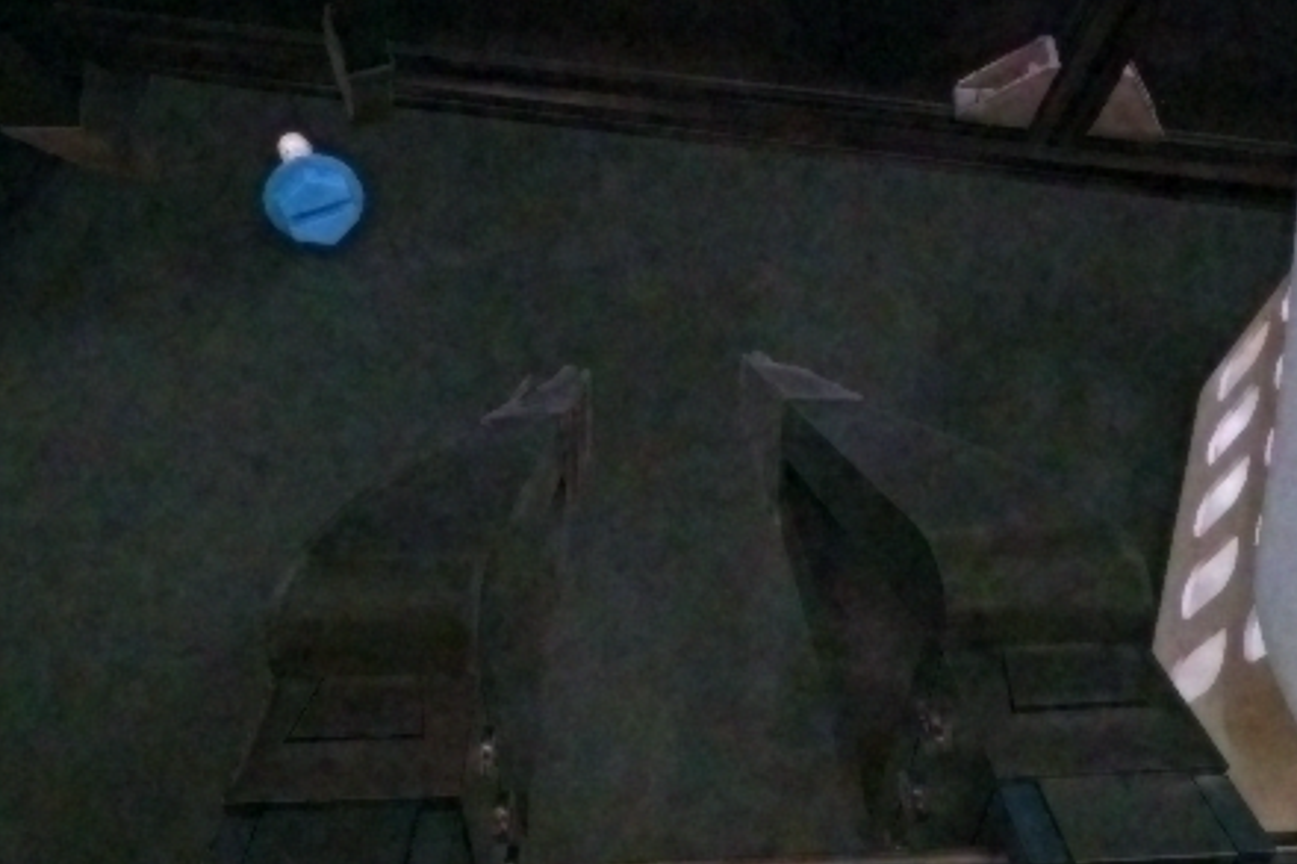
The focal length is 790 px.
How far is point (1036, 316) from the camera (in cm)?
28.6
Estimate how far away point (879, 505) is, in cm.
8.6
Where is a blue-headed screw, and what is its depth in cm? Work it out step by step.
Pixel: (325, 196)
Endpoints: (285, 232), (332, 159)
Span in pixels = √((332 − 285)² + (232 − 159)²) = 87 px
Actual span ≈ 3.1 cm
Distance = focal length × actual span / span in pixels = 790 × 3.1 / 87 = 28.1 cm
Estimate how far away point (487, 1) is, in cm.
32.4
